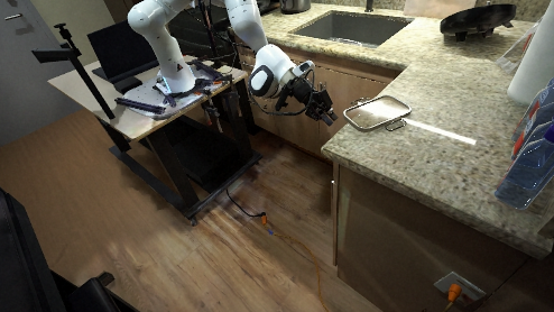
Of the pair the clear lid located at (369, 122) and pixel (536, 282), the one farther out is the clear lid located at (369, 122).
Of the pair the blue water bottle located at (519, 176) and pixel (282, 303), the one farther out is pixel (282, 303).
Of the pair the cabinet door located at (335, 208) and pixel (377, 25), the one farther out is pixel (377, 25).
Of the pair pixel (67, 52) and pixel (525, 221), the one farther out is pixel (67, 52).
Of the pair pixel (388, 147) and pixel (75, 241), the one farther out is pixel (75, 241).
